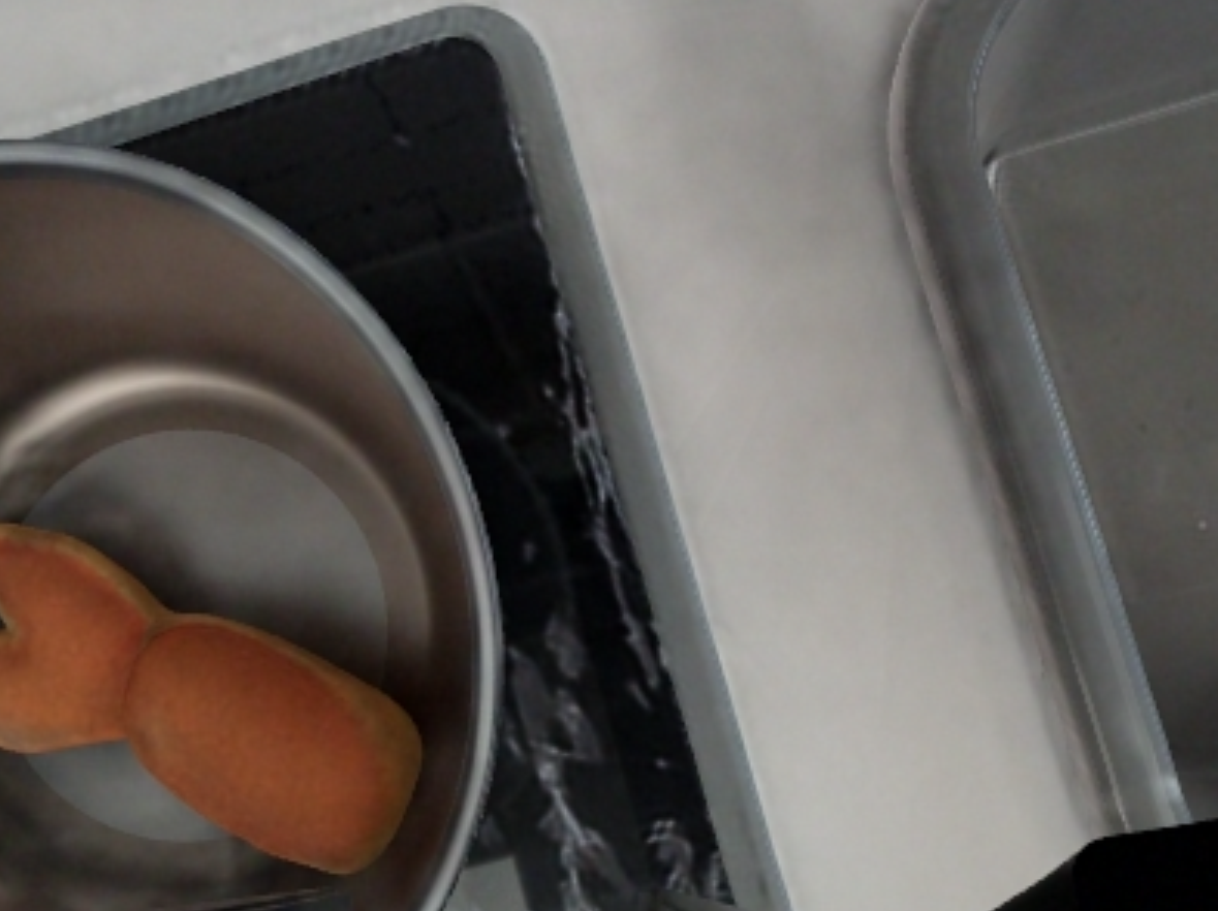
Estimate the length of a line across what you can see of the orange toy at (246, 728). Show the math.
True span ~ 6.7 cm
Opposite edges: (4, 629), (412, 796)
Apparent span = sqrt((412 - 4)**2 + (796 - 629)**2) = 441 px
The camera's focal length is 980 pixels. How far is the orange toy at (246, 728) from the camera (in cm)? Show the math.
Distance = focal length * true span / apparent span = 980 * 6.7 / 441 = 14.9 cm
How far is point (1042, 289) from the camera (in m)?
0.22
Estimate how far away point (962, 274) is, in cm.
15.4
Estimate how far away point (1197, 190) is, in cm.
22.0
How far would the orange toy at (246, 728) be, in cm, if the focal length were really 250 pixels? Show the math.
Distance = focal length * true span / apparent span = 250 * 6.7 / 441 = 3.8 cm
